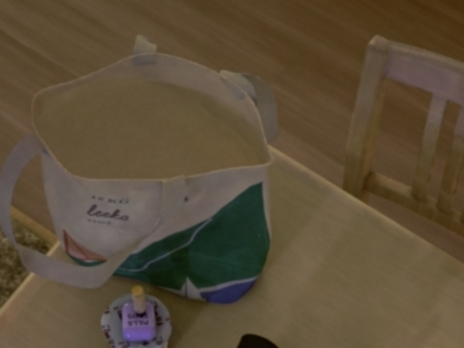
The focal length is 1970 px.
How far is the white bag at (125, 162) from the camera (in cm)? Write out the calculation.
Physical size ~ 34.7 cm
Edge pixels: (11, 149), (268, 179)
Size in the image = sqrt((268 - 11)**2 + (179 - 149)**2) = 259 px
Depth = focal length * physical size / size in the image = 1970 * 34.7 / 259 = 263.9 cm
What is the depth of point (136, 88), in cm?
270.3
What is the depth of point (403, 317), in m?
2.842
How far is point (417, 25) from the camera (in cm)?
394.0
